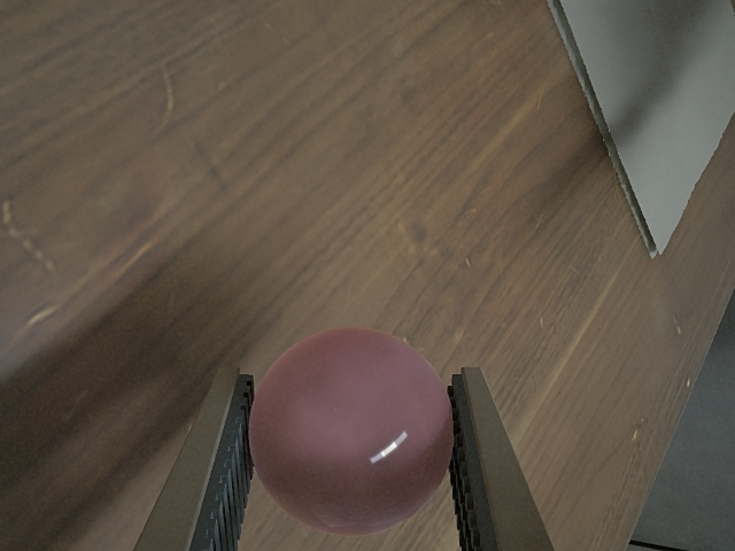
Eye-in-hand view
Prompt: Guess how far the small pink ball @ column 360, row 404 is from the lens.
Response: Depth: 134mm.

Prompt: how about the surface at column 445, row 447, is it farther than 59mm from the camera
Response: Yes

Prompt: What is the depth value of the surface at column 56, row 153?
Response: The depth is 190mm.

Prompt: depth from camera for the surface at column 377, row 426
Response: That's 133mm.

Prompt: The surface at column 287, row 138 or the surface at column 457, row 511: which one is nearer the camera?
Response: The surface at column 457, row 511 is the nearer one.

